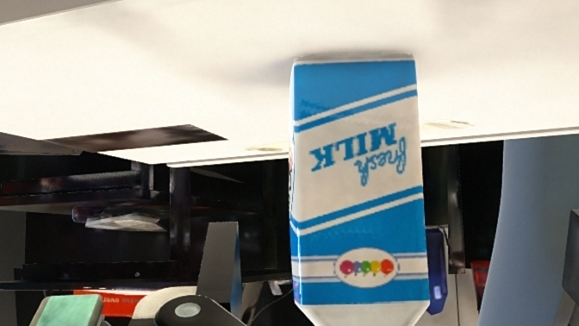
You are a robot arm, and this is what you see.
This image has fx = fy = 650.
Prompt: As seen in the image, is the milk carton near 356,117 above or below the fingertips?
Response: Above.

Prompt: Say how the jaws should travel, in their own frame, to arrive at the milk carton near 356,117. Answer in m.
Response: 0.006 left, 0.020 up, 0.039 forward

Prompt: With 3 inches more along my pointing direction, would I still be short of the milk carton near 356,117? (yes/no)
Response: No.

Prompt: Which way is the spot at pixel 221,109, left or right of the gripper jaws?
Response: left

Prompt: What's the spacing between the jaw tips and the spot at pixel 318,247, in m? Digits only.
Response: 0.031

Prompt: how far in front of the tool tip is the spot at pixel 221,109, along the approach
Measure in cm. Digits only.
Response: 11.6

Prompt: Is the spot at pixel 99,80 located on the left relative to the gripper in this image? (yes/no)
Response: Yes.

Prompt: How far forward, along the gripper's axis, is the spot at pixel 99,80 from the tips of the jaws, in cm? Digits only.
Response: 7.0

